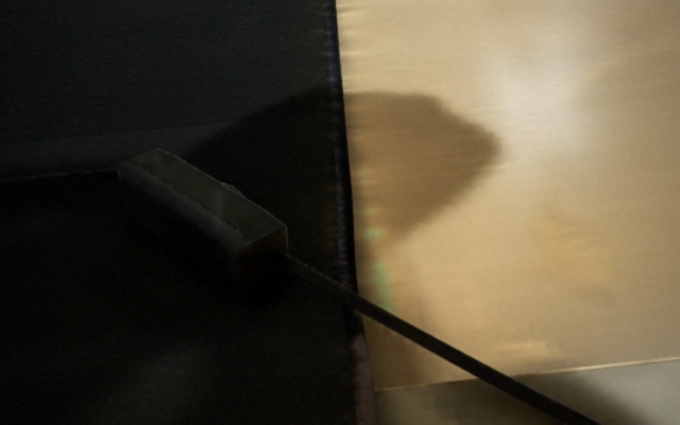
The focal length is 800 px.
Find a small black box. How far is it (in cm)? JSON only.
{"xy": [221, 248], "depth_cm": 19.1}
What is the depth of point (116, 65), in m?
0.304
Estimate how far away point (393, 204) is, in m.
0.234
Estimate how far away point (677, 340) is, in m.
0.187
